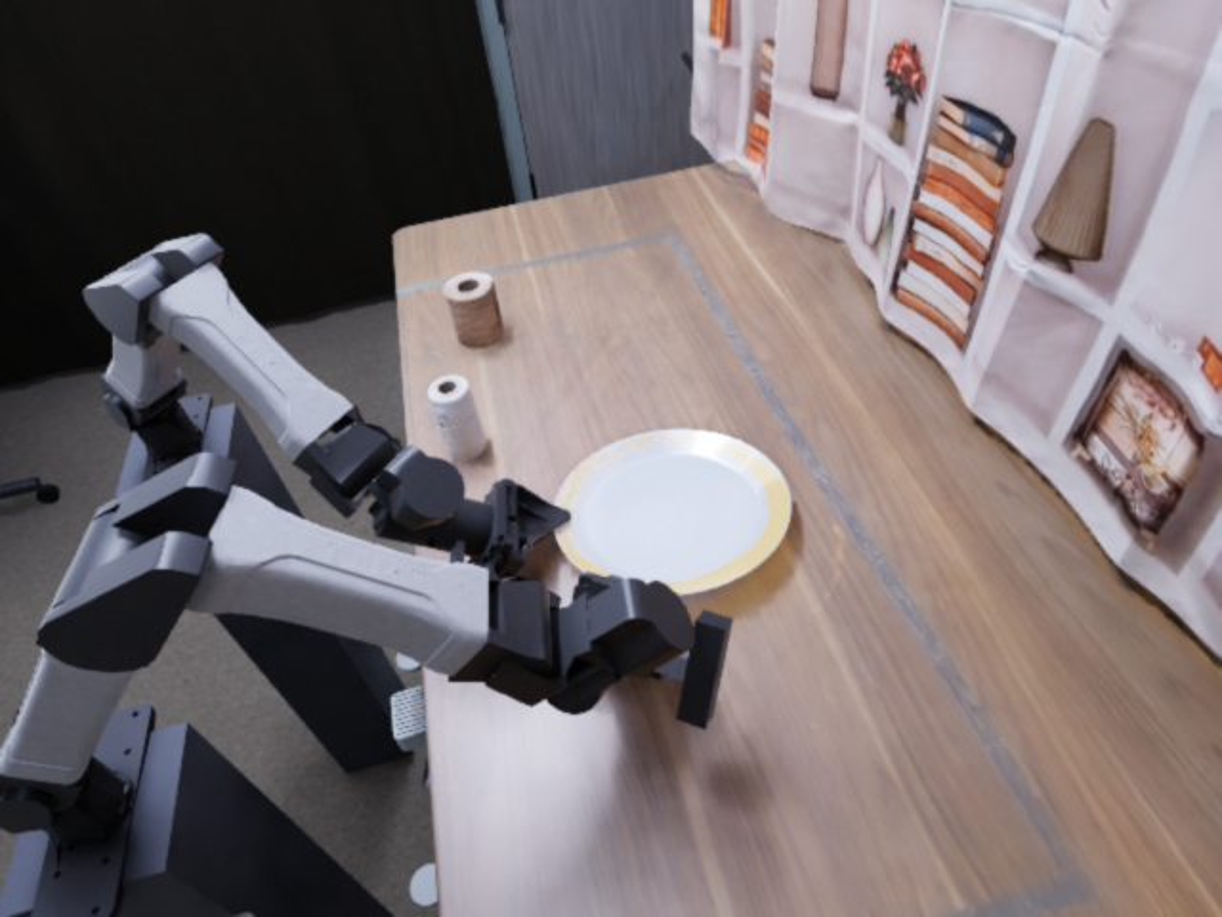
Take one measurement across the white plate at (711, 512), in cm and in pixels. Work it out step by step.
Real size ≈ 26.0 cm
Edges: (563, 482), (784, 535)
Size in pixels = √((784 − 563)² + (535 − 482)²) = 227 px
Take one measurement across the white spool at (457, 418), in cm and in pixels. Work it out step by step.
Real size ≈ 10.6 cm
Edges: (444, 376), (471, 458)
Size in pixels = √((471 − 444)² + (458 − 376)²) = 86 px
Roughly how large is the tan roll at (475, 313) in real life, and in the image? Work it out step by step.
Real size ≈ 10.9 cm
Edges: (464, 273), (486, 347)
Size in pixels = √((486 − 464)² + (347 − 273)²) = 77 px
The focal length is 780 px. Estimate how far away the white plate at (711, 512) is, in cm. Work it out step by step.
Depth = focal length × real size / size in pixels = 780 × 26.0 / 227 = 89.3 cm
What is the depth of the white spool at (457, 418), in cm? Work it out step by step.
Depth = focal length × real size / size in pixels = 780 × 10.6 / 86 = 96.1 cm
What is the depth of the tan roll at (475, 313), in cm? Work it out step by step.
Depth = focal length × real size / size in pixels = 780 × 10.9 / 77 = 110.4 cm
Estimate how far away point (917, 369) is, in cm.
101.1
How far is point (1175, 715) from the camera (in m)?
0.670
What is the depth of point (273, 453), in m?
2.341
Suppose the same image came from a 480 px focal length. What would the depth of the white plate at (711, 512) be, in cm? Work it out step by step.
Depth = focal length × real size / size in pixels = 480 × 26.0 / 227 = 55.0 cm
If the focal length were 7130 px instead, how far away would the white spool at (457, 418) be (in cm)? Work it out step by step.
Depth = focal length × real size / size in pixels = 7130 × 10.6 / 86 = 878.8 cm
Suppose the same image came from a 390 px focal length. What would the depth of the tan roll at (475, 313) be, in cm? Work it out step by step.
Depth = focal length × real size / size in pixels = 390 × 10.9 / 77 = 55.2 cm
